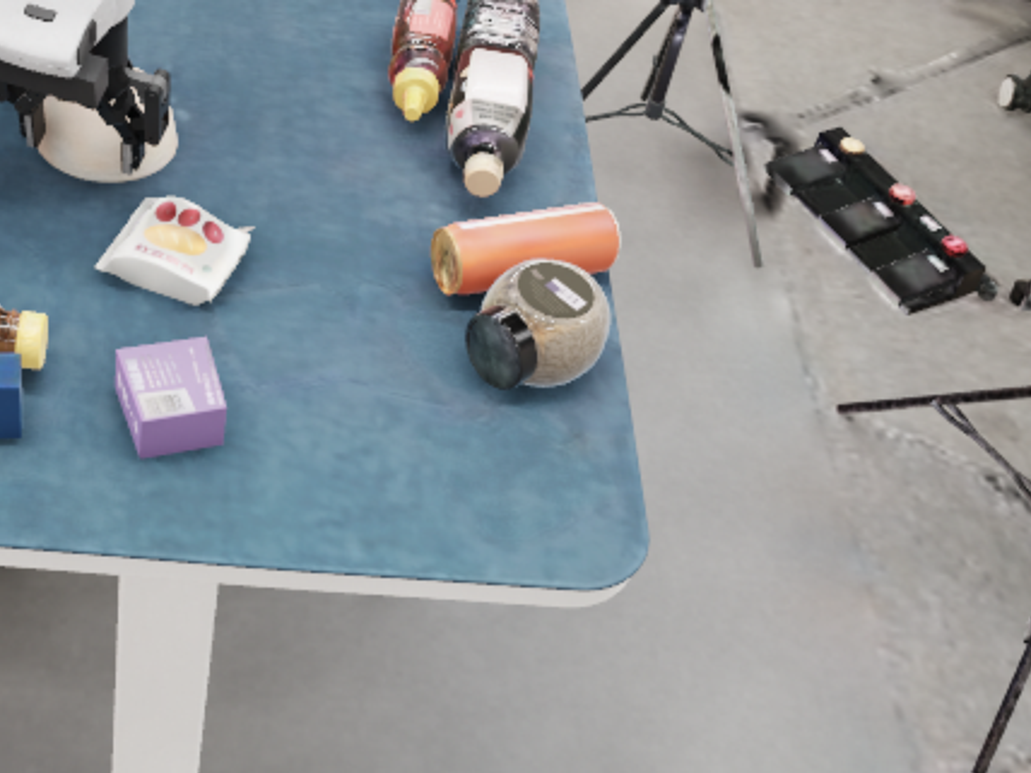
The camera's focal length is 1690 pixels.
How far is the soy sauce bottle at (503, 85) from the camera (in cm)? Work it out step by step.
Actual size ≈ 6.9 cm
Endpoints: (452, 78), (532, 90)
Size in the image = √((532 − 452)² + (90 − 78)²) = 81 px
Distance from the camera = focal length × actual size / size in the image = 1690 × 6.9 / 81 = 144.0 cm
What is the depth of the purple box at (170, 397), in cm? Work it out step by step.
Actual size ≈ 8.1 cm
Endpoints: (161, 343), (180, 452)
Size in the image = √((180 − 161)² + (452 − 343)²) = 111 px
Distance from the camera = focal length × actual size / size in the image = 1690 × 8.1 / 111 = 123.3 cm
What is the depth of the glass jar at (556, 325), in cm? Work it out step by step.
Actual size ≈ 9.5 cm
Endpoints: (518, 264), (585, 371)
Size in the image = √((585 − 518)² + (371 − 264)²) = 126 px
Distance from the camera = focal length × actual size / size in the image = 1690 × 9.5 / 126 = 127.4 cm
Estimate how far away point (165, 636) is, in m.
1.431
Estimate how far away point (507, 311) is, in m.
1.242
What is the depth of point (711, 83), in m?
2.884
